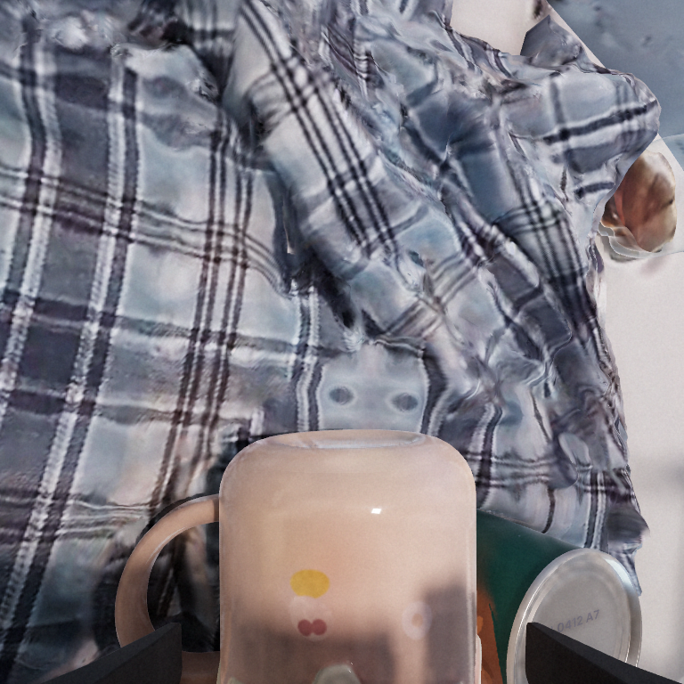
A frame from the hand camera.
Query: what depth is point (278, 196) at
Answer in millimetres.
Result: 194 millimetres.
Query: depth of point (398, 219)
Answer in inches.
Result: 8.1 inches.
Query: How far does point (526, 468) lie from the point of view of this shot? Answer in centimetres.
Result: 22.2 centimetres.
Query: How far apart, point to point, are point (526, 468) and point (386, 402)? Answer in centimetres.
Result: 7.2 centimetres.
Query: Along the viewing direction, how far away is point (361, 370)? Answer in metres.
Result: 0.217 metres.
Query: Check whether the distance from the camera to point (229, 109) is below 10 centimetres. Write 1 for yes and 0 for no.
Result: 0
